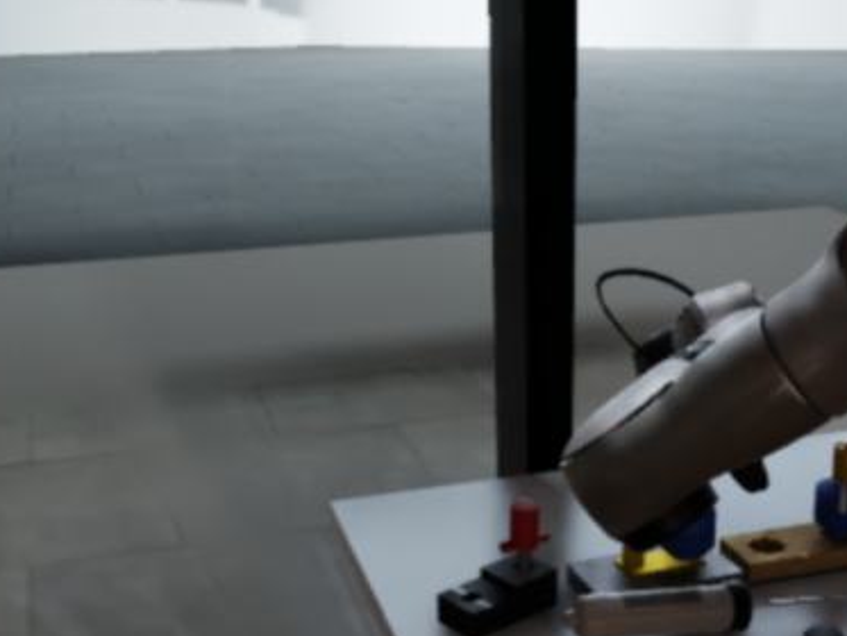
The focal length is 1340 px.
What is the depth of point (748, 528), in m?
1.210
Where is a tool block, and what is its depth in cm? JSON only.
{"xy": [489, 605], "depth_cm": 102.1}
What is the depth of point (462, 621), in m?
1.021
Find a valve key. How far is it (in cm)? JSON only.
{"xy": [521, 530], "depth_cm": 103.9}
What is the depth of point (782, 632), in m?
1.032
